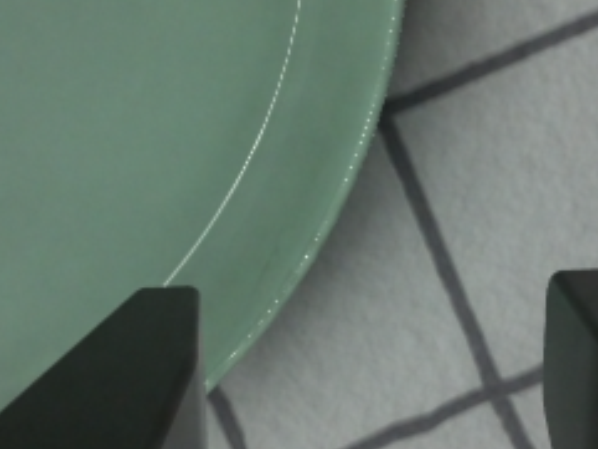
### What is the distance between the camera and the spot at column 169, row 137?
The depth is 24.1cm.

### What is the distance between the camera and the spot at column 574, row 212?
The depth is 25.0cm.

### What is the distance between the camera and the spot at column 485, row 380?
The depth is 25.7cm.

